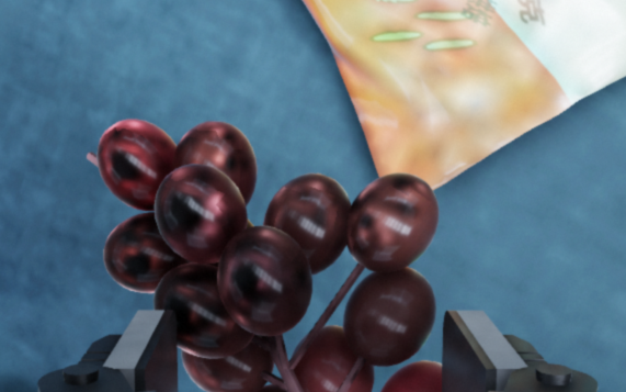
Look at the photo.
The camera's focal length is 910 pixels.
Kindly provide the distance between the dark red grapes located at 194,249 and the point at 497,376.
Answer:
0.063 m
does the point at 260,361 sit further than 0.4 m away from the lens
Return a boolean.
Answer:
false
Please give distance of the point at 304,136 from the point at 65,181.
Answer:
0.092 m
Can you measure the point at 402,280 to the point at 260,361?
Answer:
0.033 m
